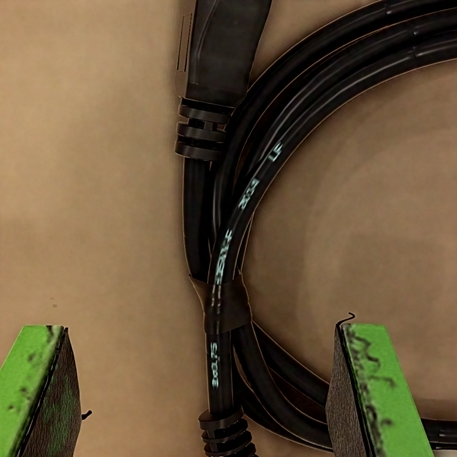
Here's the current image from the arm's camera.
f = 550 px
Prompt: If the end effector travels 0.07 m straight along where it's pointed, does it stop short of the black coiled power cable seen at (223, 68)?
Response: Nope

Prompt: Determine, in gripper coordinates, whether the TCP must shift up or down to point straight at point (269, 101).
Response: To aim directly at point (269, 101), the end effector must shift, in its own frame, up.

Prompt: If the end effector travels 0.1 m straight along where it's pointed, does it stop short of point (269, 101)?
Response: Nope

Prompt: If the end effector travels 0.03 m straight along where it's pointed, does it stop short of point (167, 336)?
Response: Yep

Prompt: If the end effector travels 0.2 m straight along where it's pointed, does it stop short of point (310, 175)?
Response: Nope

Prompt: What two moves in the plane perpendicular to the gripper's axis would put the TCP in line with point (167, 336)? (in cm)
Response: The in-plane displacement from the gripper axis to point (167, 336) amounts to 1.4 cm to the left and 3.5 cm down.

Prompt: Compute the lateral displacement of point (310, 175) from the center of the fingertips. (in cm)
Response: Around 2.7 cm to the right.

